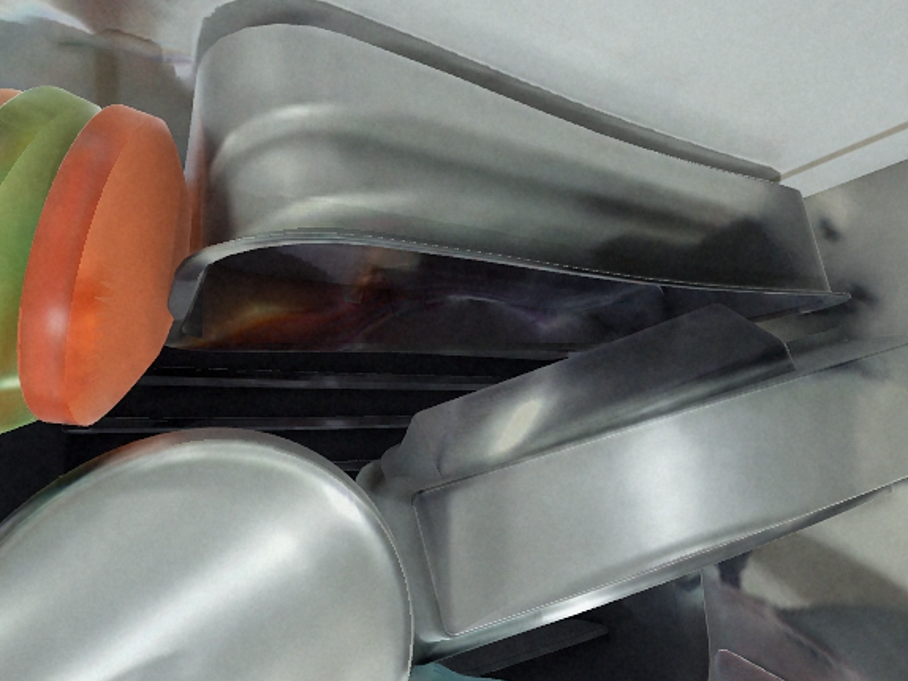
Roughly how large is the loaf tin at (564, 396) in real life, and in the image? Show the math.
Actual size ~ 19.2 cm
Edge pixels: (384, 453), (768, 332)
Apparent size = sqrt((768 - 384)**2 + (453 - 332)**2) = 403 px
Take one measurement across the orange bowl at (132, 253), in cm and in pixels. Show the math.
Actual size ~ 8.7 cm
Edge pixels: (71, 424), (140, 110)
Apparent size = sqrt((140 - 71)**2 + (424 - 110)**2) = 321 px
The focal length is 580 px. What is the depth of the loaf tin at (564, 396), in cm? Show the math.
Distance = focal length * actual size / apparent size = 580 * 19.2 / 403 = 27.6 cm
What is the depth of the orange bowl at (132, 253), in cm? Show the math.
Distance = focal length * actual size / apparent size = 580 * 8.7 / 321 = 15.7 cm
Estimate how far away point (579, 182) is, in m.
0.21
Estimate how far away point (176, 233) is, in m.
0.18
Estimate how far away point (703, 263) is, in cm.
24.5
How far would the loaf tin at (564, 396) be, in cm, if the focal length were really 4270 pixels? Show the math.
Distance = focal length * actual size / apparent size = 4270 * 19.2 / 403 = 203.4 cm
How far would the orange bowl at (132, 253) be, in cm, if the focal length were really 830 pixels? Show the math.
Distance = focal length * actual size / apparent size = 830 * 8.7 / 321 = 22.5 cm
